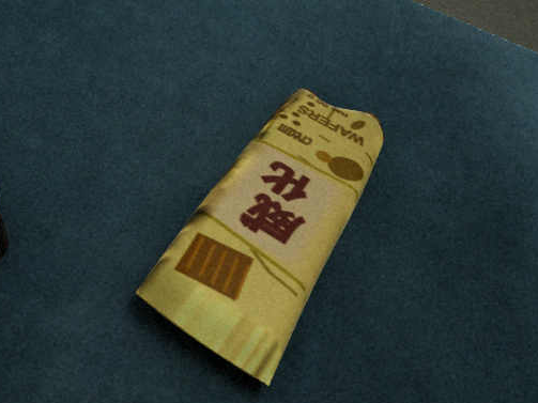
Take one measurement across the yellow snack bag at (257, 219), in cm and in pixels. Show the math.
Real size ≈ 5.9 cm
Edge pixels: (207, 195), (330, 254)
Apparent size = √((330 - 207)² + (254 - 195)²) = 136 px
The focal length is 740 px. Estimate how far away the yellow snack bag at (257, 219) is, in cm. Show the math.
Distance from the camera = focal length × real size / apparent size = 740 × 5.9 / 136 = 32.1 cm
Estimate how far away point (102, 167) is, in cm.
34.7
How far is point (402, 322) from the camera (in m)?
0.33
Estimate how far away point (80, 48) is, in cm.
41.2
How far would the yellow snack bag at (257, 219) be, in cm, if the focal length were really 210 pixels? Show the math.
Distance from the camera = focal length × real size / apparent size = 210 × 5.9 / 136 = 9.1 cm
